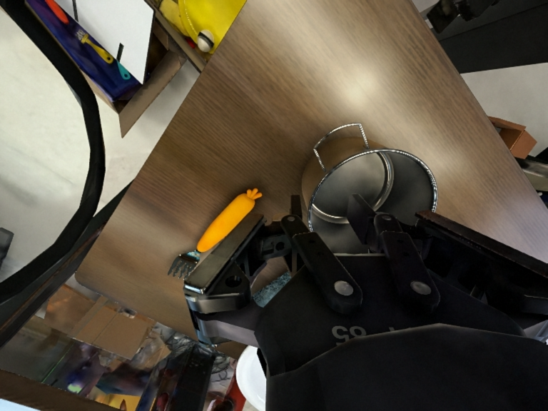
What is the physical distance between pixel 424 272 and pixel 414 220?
0.118 meters

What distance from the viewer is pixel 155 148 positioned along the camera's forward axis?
0.679ft

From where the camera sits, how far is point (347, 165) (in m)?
0.214

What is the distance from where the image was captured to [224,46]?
0.172m

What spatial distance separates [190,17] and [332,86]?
600mm

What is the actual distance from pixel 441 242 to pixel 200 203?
20.5cm

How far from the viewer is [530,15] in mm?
258

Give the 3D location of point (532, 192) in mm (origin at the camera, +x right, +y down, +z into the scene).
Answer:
(269, -14, 227)

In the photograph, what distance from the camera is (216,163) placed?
213 millimetres

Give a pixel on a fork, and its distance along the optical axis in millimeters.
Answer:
(230, 217), 222 millimeters

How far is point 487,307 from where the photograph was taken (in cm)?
7.2

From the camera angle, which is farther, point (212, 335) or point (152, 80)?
point (152, 80)

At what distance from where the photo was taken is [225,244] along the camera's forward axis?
0.098 metres

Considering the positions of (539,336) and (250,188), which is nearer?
(539,336)

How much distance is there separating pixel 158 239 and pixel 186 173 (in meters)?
0.092

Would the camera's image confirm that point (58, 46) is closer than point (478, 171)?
Yes

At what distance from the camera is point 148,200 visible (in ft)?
0.757

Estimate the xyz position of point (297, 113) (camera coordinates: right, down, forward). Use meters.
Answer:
(0.021, -0.082, 0.193)
